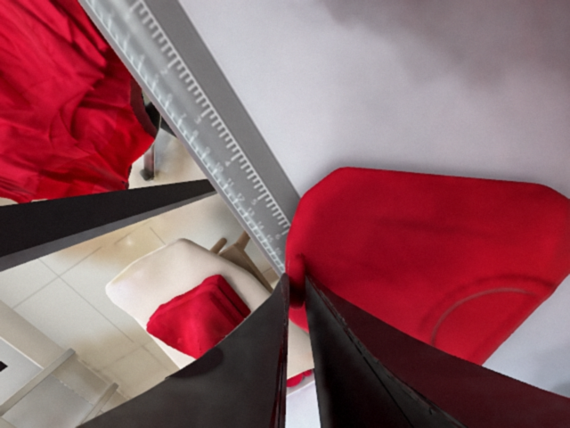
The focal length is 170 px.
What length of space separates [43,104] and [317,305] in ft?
1.730

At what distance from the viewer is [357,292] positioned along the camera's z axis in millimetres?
106

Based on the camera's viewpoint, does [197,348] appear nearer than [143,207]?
No

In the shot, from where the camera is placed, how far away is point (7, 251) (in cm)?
16.9

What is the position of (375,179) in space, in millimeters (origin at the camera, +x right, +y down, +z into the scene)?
(46, -17, 88)

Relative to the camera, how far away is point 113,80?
0.294 metres

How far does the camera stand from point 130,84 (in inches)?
12.27

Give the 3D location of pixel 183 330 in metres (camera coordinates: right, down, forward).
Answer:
(-0.236, 0.269, 0.401)

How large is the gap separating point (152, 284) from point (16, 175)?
1.107 ft

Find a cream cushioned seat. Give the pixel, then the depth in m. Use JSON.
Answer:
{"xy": [165, 263], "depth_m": 0.413}

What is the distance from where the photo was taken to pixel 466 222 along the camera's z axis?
0.306 feet

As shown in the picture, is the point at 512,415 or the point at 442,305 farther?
the point at 442,305

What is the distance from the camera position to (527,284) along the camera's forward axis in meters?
0.102

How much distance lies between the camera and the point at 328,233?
96 millimetres

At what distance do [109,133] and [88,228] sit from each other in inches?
9.36

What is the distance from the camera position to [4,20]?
0.816 feet

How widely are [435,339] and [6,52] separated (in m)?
0.635

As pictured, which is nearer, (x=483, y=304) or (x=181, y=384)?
(x=181, y=384)
